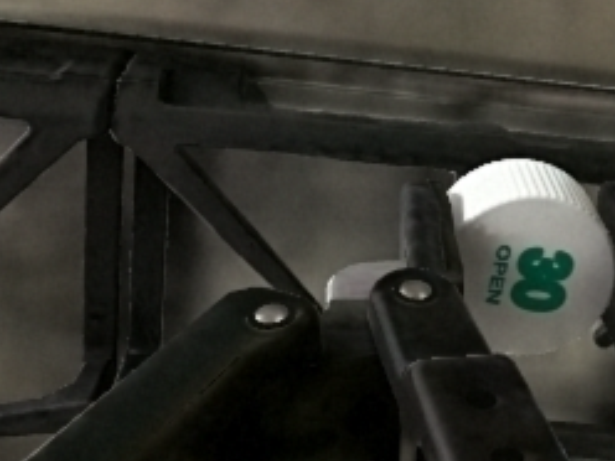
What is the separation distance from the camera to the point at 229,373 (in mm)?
109

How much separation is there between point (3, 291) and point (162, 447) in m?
0.299

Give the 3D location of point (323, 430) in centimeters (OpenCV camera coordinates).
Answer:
(0.2, 2.4, 12.1)

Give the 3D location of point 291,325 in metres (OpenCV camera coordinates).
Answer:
(-0.002, 0.011, 0.117)

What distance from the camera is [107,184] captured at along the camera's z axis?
31.1 centimetres

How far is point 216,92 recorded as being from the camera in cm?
27.8

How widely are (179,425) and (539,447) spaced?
1.41 inches

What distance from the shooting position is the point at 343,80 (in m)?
0.296

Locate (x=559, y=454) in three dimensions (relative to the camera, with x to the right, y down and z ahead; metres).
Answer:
(0.023, 0.020, 0.087)

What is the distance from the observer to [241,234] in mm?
286

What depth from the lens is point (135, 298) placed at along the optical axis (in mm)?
327

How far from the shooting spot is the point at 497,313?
0.159 m

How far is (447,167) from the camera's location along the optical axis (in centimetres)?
27.5

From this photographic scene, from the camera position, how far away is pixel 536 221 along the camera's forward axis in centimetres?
15.2
